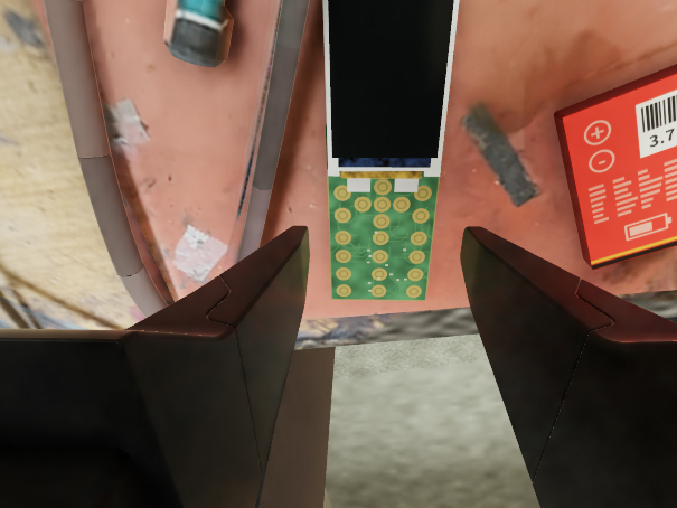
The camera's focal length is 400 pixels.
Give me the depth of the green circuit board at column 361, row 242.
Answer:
~13.0 centimeters
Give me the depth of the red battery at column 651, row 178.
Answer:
~11.0 centimeters
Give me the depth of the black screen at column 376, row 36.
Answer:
~9.6 centimeters
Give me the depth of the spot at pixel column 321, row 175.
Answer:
~12.0 centimeters
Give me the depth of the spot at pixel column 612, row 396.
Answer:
~5.4 centimeters
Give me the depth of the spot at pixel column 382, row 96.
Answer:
~10.3 centimeters
